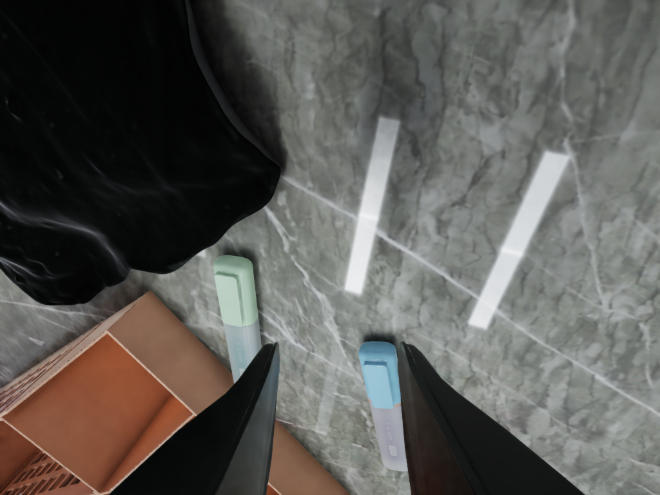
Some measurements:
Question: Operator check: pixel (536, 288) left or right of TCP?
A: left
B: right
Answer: B

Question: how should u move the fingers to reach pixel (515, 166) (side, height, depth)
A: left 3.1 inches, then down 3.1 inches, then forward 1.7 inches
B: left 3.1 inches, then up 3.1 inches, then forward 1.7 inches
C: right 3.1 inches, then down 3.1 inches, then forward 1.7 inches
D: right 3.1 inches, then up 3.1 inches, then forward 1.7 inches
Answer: D

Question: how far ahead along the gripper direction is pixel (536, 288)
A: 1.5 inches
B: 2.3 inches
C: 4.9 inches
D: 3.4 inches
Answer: B

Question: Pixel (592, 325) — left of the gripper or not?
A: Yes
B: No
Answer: B

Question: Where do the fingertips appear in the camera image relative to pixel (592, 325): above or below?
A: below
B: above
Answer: A

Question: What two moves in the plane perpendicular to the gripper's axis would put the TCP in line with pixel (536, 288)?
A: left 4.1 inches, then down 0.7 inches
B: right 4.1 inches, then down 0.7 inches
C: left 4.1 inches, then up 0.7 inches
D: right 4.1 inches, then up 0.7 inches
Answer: D

